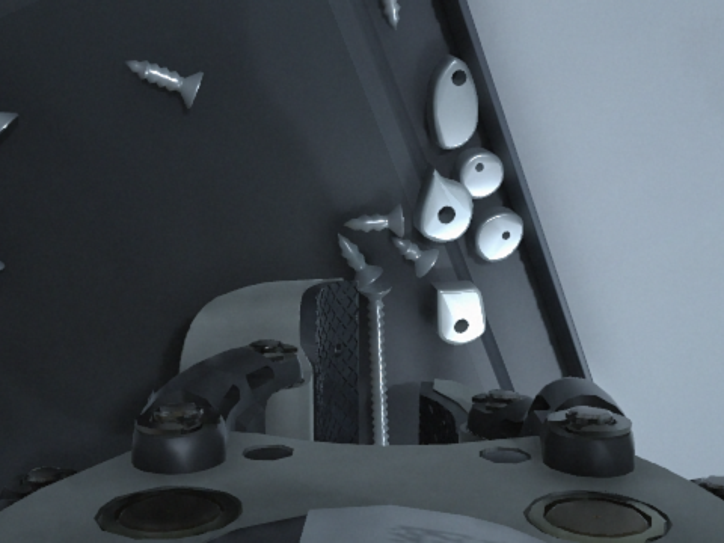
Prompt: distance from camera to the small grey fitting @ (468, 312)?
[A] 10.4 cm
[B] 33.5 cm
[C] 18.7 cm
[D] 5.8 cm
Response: [C] 18.7 cm

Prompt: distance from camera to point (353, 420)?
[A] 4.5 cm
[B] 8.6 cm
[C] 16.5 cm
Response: [C] 16.5 cm

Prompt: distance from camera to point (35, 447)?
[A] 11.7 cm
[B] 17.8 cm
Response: [B] 17.8 cm

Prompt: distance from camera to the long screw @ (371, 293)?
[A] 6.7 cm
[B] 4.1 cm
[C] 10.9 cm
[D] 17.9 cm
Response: [D] 17.9 cm

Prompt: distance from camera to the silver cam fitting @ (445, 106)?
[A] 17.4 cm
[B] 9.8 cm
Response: [A] 17.4 cm

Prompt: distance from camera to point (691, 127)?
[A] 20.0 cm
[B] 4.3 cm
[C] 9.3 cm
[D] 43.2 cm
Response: [A] 20.0 cm

